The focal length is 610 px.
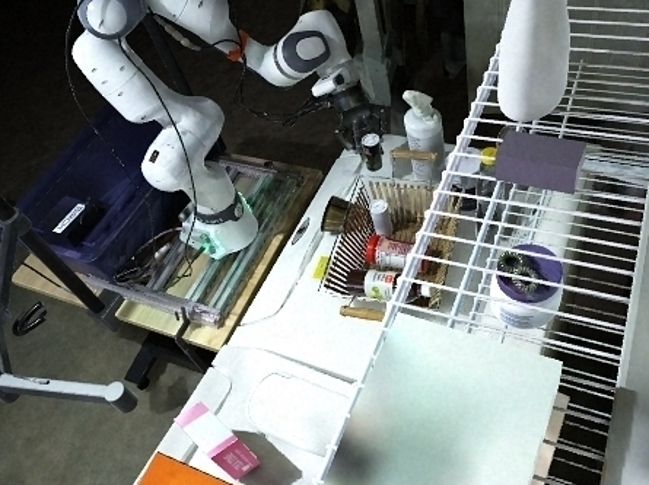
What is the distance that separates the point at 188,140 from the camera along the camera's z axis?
1.355 metres

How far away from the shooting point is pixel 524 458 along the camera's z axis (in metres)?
0.371

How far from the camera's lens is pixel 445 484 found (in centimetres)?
37.5

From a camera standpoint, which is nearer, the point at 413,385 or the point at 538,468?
the point at 413,385

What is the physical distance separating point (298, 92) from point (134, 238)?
1.871 m

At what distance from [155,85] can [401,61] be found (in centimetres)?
204.9

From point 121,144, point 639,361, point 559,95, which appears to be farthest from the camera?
point 121,144

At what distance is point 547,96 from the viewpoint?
0.570 meters

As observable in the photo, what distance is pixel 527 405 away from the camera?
39.0 cm

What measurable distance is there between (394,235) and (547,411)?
3.410 ft

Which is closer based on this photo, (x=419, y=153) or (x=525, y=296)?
(x=525, y=296)

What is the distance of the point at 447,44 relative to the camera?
2.955 m

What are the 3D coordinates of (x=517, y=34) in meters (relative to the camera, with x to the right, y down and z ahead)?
(0.171, -0.185, 0.531)

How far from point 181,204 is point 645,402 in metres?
1.566

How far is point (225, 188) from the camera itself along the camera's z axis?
1.496 m

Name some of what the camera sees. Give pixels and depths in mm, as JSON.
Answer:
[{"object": "purple-grey box", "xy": [547, 171], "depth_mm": 517}, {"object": "pale green box", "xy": [414, 462], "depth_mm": 386}, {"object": "black box", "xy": [67, 217], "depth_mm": 1600}]

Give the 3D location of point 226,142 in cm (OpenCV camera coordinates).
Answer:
(-50.7, -52.6, 319.2)

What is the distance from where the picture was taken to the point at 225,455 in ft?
3.472
